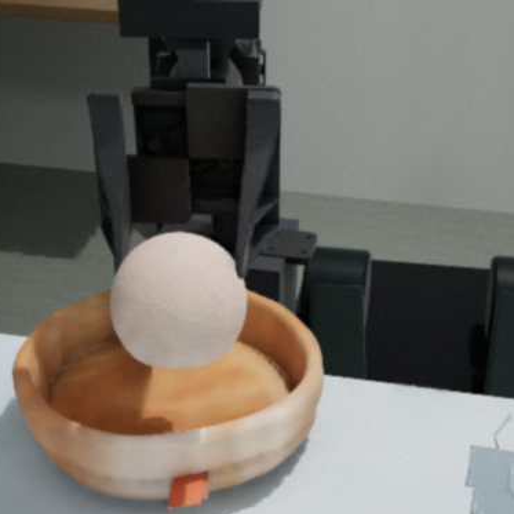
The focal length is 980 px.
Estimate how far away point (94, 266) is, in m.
2.52
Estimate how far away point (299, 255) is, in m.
1.20
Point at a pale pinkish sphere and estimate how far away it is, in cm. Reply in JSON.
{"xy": [153, 290], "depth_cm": 57.4}
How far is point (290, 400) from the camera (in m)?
0.69
